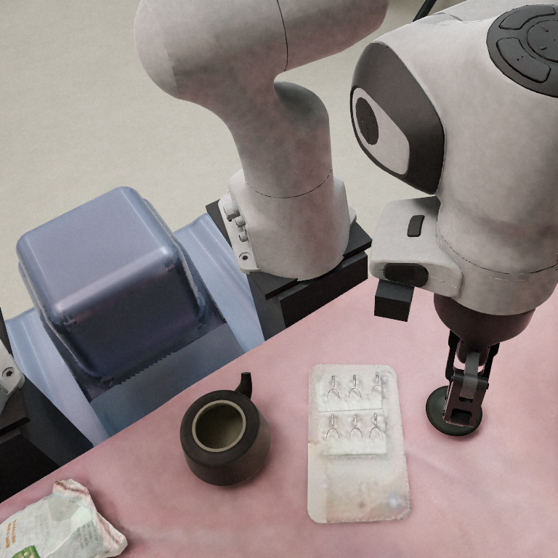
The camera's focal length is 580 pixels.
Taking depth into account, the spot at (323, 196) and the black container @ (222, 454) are 322 millimetres apart.
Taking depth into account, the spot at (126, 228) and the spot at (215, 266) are 451 millimetres apart.
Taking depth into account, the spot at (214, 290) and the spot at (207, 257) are 97 millimetres apart.
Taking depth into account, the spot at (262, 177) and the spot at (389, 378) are 277 millimetres apart.
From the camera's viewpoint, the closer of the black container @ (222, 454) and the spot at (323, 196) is the black container @ (222, 454).
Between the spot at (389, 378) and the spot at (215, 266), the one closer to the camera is the spot at (389, 378).
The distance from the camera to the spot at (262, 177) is 663 millimetres.
